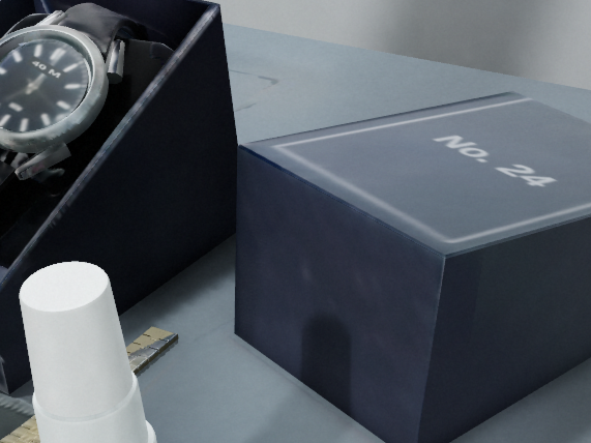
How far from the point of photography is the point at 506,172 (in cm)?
46.6

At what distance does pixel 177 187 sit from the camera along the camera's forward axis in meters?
0.513

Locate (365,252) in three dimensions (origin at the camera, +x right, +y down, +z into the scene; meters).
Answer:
(0.018, 0.008, 0.436)

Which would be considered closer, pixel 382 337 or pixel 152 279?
pixel 382 337

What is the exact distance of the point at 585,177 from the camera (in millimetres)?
468

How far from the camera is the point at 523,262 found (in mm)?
433

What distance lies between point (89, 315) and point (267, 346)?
162mm

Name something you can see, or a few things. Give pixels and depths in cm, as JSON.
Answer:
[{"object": "navy watch box lid", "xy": [538, 207], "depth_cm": 44.5}, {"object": "white spray bottle cap", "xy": [96, 360], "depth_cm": 32.9}]

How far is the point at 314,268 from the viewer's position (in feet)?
1.495

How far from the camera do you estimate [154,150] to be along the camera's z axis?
499mm

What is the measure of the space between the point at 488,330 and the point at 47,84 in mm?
152

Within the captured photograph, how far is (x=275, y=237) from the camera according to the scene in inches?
18.34

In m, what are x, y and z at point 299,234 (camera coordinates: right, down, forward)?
(0.001, 0.004, 0.457)

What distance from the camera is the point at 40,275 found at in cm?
33.3

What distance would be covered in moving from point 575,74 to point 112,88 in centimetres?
19.2

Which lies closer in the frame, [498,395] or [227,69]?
[498,395]

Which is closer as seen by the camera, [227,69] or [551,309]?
[551,309]

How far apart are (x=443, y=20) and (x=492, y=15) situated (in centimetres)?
2.1
